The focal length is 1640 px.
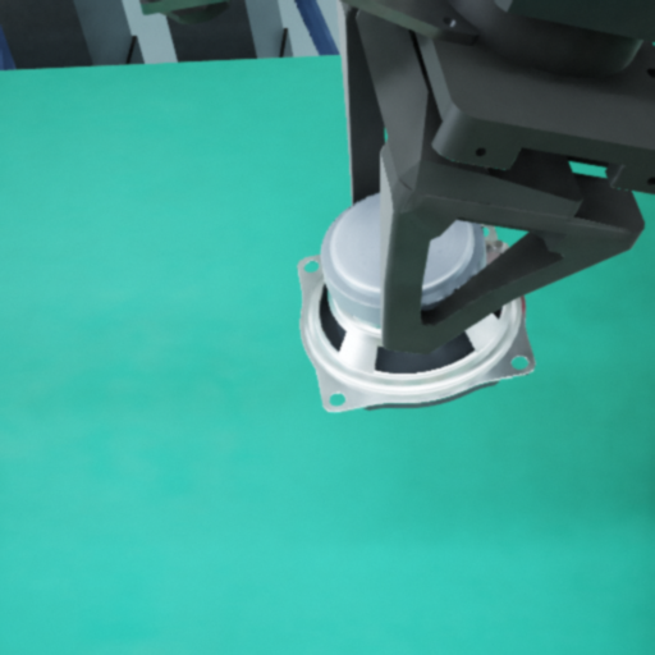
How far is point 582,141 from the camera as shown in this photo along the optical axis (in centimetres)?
37.5

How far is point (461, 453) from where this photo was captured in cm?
57.1

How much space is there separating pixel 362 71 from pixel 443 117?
0.274 feet

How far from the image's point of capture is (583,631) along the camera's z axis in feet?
1.703

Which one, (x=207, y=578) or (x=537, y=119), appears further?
(x=207, y=578)

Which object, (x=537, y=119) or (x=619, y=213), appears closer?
(x=537, y=119)

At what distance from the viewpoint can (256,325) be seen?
0.624 meters

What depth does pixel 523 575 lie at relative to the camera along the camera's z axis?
53.6 centimetres

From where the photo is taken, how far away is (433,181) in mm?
384

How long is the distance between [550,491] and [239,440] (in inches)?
4.44

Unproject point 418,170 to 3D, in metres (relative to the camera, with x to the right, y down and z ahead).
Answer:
(0.021, -0.036, 0.381)

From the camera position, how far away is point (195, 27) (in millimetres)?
895

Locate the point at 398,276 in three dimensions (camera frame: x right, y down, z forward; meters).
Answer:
(0.018, -0.013, 0.424)

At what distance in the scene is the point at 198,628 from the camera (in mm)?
538

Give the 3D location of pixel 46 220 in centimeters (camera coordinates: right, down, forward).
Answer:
(-11.6, -4.4, 67.8)

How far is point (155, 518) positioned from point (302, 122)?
20.5 cm

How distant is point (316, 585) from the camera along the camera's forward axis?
0.544 meters

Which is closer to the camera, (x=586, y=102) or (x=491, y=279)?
(x=586, y=102)

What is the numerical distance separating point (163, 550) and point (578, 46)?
254 millimetres

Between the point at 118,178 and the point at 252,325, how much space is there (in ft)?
0.353

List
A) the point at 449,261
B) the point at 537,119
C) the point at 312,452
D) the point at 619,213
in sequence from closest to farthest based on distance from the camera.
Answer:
the point at 537,119 → the point at 619,213 → the point at 449,261 → the point at 312,452

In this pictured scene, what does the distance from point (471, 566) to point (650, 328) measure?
12.0 cm

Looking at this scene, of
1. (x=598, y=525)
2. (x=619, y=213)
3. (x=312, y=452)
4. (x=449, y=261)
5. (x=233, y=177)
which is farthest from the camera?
(x=233, y=177)
